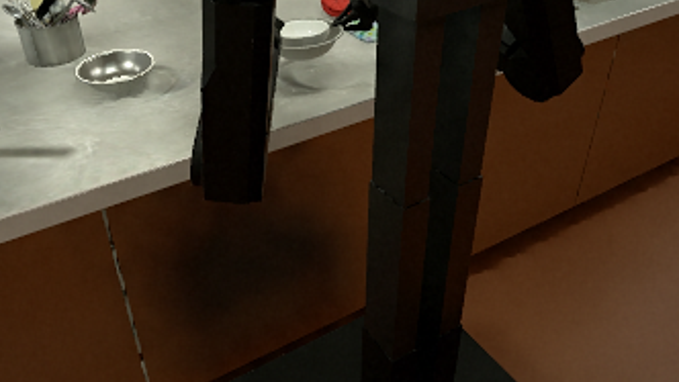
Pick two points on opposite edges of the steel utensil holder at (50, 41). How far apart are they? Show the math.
Real span ≈ 10.3 cm
Edges: (49, 26), (52, 67)
Span in the image = √((52 − 49)² + (67 − 26)²) = 41 px
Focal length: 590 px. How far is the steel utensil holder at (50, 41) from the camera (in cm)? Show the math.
Distance = focal length × real span / span in the image = 590 × 10.3 / 41 = 148.2 cm
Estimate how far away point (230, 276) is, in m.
1.333
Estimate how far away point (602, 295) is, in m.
1.774
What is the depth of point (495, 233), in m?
1.787
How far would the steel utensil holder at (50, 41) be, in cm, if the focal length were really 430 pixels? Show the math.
Distance = focal length × real span / span in the image = 430 × 10.3 / 41 = 108.0 cm
